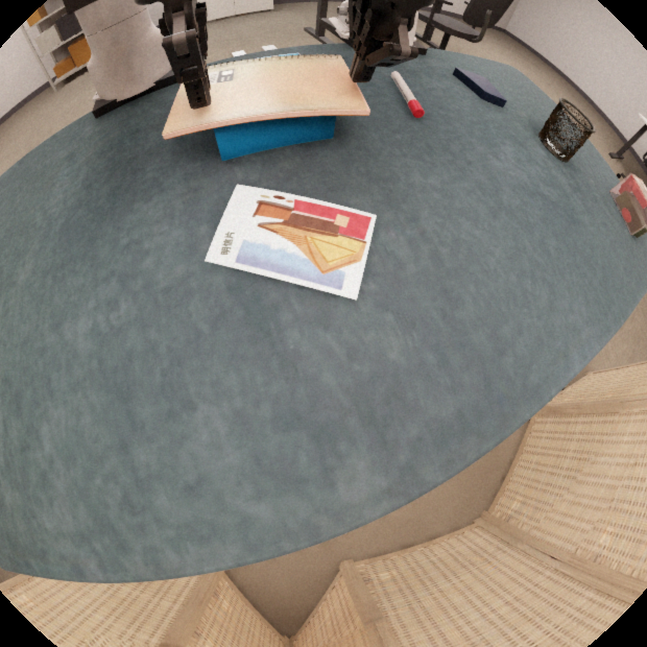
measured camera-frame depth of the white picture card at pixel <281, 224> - 26.1 centimetres
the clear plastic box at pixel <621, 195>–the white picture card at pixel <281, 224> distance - 70.6 centimetres
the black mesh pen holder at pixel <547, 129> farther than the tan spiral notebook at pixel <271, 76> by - 8.9 centimetres
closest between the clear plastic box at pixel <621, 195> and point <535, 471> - the clear plastic box at pixel <621, 195>
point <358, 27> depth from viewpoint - 17.2 centimetres
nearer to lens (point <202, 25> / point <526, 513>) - point <202, 25>
